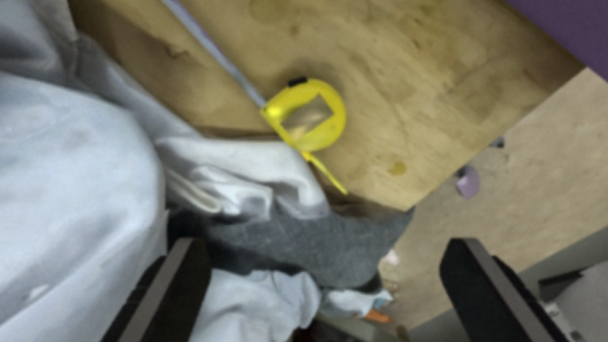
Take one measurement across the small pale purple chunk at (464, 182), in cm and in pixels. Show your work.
Physical size ≈ 11.5 cm
Opposite edges: (457, 189), (477, 173)
Size in the image = sqrt((477 - 457)^2 + (189 - 173)^2) = 26 px
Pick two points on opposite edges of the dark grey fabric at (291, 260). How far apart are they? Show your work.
Physical size ≈ 11.6 cm
Opposite edges: (291, 211), (291, 333)
Size in the image = 333 - 211 = 122 px
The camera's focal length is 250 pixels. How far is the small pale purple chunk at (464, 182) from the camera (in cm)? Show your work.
Distance = focal length * physical size / size in the image = 250 * 11.5 / 26 = 110.6 cm
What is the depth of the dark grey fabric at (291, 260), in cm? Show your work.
Distance = focal length * physical size / size in the image = 250 * 11.6 / 122 = 23.8 cm
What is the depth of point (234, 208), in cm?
23.1
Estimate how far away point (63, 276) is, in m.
0.10
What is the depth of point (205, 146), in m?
0.22
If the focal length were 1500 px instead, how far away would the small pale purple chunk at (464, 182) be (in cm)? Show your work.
Distance = focal length * physical size / size in the image = 1500 * 11.5 / 26 = 663.5 cm
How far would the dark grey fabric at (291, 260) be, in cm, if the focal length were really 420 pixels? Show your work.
Distance = focal length * physical size / size in the image = 420 * 11.6 / 122 = 39.9 cm
